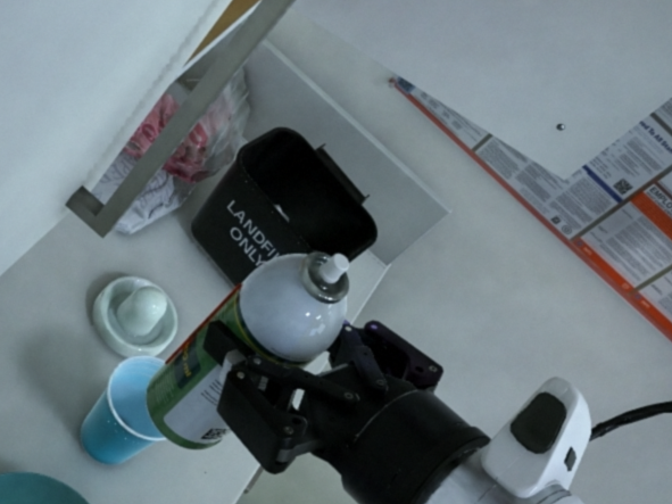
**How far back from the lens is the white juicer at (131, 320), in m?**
The white juicer at (131, 320) is at a depth of 1.3 metres.

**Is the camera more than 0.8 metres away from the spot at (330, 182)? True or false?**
True.

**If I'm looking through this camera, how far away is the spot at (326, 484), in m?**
The scene depth at the spot at (326, 484) is 2.0 metres.

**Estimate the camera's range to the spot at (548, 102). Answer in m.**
The distance between the camera and the spot at (548, 102) comes out to 1.0 metres.

